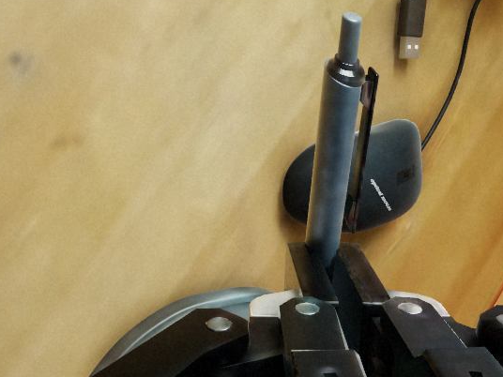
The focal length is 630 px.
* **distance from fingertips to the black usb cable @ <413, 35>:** 230 mm
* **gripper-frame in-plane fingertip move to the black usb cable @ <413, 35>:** 86 mm right and 51 mm up
